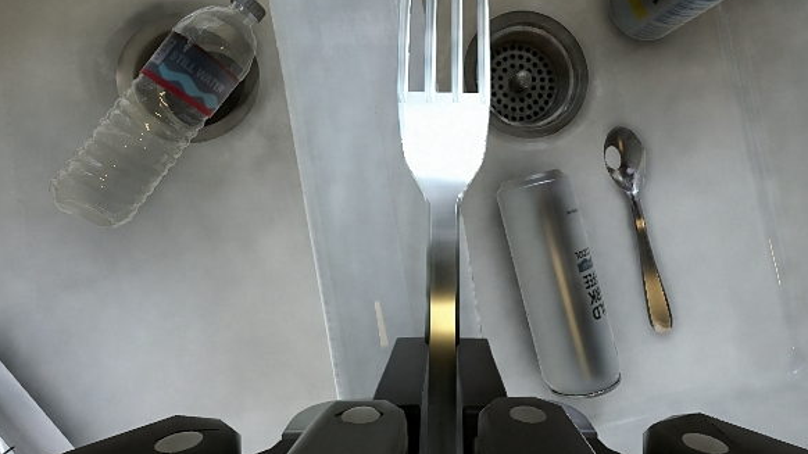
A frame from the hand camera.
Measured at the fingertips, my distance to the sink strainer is 0.338 m.
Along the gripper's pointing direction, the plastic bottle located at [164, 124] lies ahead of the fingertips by 0.220 m.
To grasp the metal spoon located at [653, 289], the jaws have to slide right.
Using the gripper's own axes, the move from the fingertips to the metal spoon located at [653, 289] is 0.176 m right, 0.026 m down and 0.268 m forward.
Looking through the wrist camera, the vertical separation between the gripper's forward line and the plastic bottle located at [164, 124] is 0.103 m up.
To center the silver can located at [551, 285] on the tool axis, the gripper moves 0.076 m right and 0.012 m down.
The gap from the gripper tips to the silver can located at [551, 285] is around 0.220 m.
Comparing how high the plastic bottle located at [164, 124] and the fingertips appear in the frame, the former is higher.
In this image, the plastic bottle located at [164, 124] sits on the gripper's left.
